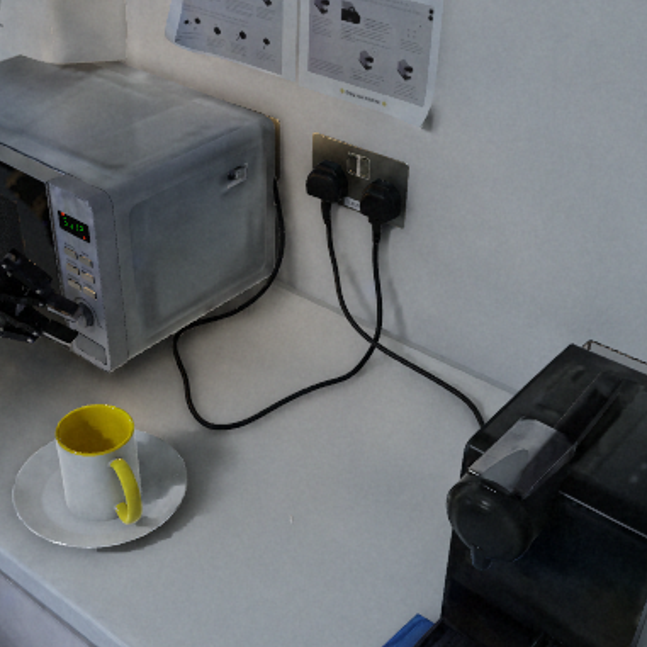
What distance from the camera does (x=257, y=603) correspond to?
1003mm

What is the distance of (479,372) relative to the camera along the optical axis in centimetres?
131.3

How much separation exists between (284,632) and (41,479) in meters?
0.334

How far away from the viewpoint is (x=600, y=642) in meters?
0.849

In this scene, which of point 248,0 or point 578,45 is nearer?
point 578,45

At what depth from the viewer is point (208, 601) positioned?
1.002 meters

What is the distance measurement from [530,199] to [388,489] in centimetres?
35.3

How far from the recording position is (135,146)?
1249mm

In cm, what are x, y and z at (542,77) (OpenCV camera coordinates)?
(22.1, -24.9, 108.4)

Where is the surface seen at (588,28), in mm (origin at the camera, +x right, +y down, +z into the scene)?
(253, -283, 1031)

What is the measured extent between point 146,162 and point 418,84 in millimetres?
323

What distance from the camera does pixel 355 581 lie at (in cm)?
103.1

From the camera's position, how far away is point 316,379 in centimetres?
130.0

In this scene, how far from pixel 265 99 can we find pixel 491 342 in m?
0.420

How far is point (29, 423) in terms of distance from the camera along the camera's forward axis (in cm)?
121.3

